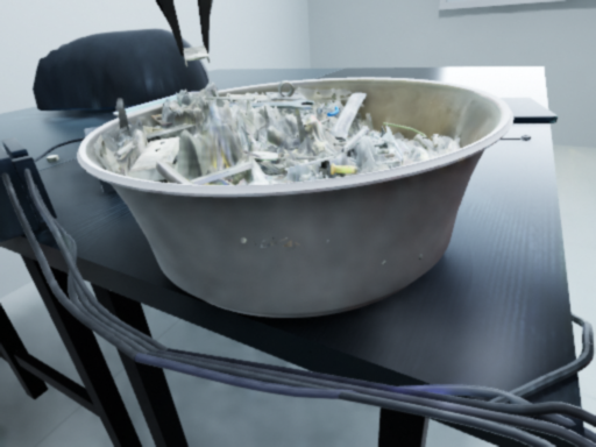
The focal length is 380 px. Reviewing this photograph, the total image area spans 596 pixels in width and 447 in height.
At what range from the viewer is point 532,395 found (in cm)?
17.3

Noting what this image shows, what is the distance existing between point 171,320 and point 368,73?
1.042 meters

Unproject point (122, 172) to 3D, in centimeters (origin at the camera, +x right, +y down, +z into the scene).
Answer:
(-10.1, -2.9, 21.9)

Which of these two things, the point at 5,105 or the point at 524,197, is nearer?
the point at 524,197

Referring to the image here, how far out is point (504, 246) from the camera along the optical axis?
28.1cm

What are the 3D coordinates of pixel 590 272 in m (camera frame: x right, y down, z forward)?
(1.077, 0.182, 1.391)

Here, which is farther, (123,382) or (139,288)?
(123,382)

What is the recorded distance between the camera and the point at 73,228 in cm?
35.4

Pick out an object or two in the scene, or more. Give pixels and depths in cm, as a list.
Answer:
- large round bowl [214, 228]: 17.8 cm

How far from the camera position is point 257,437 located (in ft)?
3.024

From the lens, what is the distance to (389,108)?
354mm

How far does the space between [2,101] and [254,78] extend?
94.3cm

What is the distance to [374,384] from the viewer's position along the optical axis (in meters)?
0.176

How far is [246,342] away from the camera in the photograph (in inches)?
9.60

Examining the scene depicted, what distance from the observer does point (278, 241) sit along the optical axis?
178mm

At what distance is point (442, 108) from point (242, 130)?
16.5 centimetres

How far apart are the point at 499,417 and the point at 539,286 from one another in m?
0.112

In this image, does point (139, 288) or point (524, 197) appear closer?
point (139, 288)
